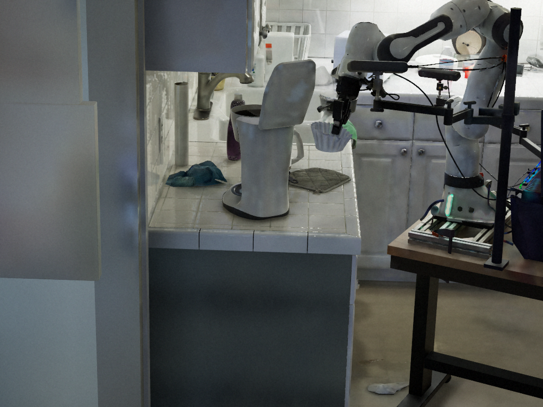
Checking: how far is the white coffee maker at column 269, row 154 from my camera right now in m?
About 3.34 m.
Give the depth of the white coffee filter at column 321, row 142 relative to the camera. Answer in m.
About 3.40 m.
Tell me the distance from the viewpoint to the point at column 68, row 389. Answer in m.
Estimated at 3.38 m.
Tell me the distance from the viewpoint to the point at column 222, row 357. Answer in m.
Roughly 3.45 m from the viewpoint.
Judging by depth only, is the point at column 195, row 156 nearer to the viewer than the point at column 398, row 335? (yes/no)
yes
How far is the white coffee maker at column 269, row 154 located from the white coffee filter at column 321, row 142 in m?
Roughly 0.17 m in a straight line.
how far away is the point at column 303, row 200 from the camera in this shot
Answer in m.
Approximately 3.59 m.
Calculate the distance from the point at column 398, row 335 to the point at column 68, row 389. Answer in m.
About 1.79 m, straight-line.
